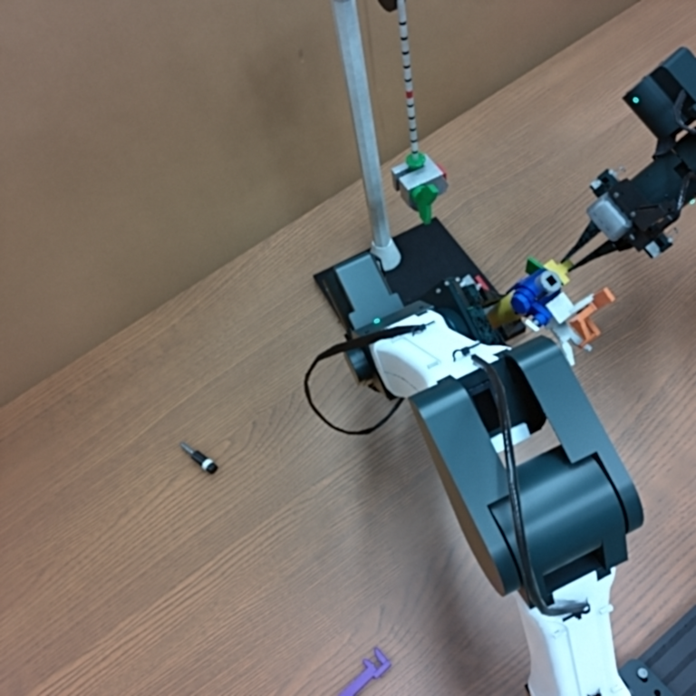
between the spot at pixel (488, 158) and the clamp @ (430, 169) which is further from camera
the spot at pixel (488, 158)
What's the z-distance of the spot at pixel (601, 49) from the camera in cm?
125.7 centimeters
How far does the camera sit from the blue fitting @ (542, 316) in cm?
74.4 centimeters
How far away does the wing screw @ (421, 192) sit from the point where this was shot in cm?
74.4 centimeters
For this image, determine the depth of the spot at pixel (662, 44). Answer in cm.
124.1 centimeters
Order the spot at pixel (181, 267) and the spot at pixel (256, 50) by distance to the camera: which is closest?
the spot at pixel (256, 50)
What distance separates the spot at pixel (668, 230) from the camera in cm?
102.8 centimeters
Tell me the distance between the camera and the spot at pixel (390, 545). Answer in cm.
84.3 centimeters
